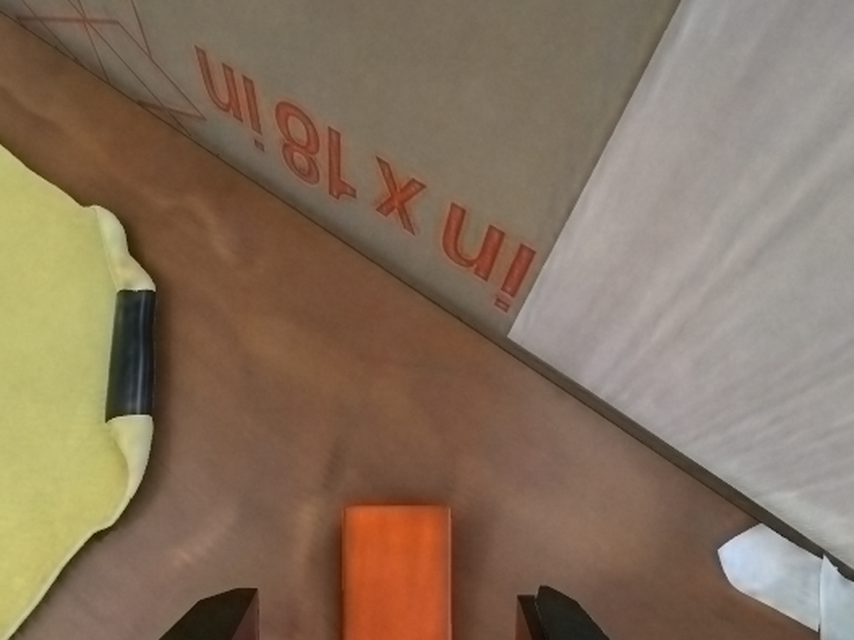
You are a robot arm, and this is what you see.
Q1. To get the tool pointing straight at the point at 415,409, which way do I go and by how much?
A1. Go 0.8 cm right and 2.6 cm up.

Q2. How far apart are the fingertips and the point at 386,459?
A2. About 6.2 cm.

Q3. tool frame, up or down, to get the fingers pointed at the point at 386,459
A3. Move up.

